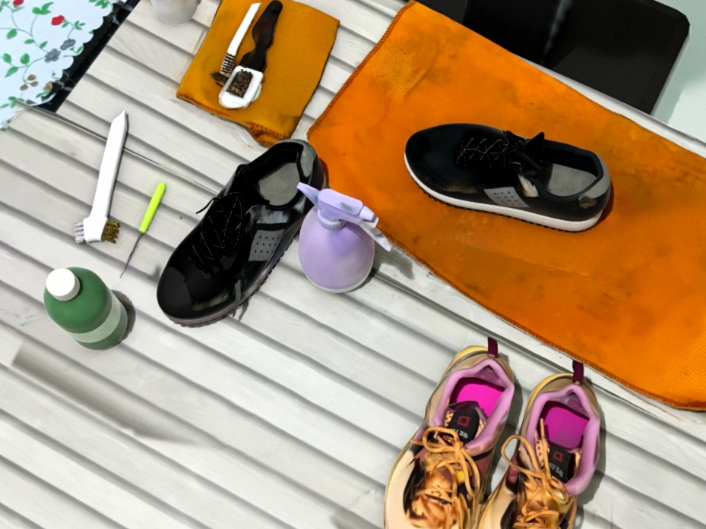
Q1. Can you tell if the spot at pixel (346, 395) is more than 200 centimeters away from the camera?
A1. nope

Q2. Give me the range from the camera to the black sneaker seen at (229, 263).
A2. roughly 111.1 centimeters

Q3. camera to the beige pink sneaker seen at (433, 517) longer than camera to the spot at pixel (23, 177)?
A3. nope

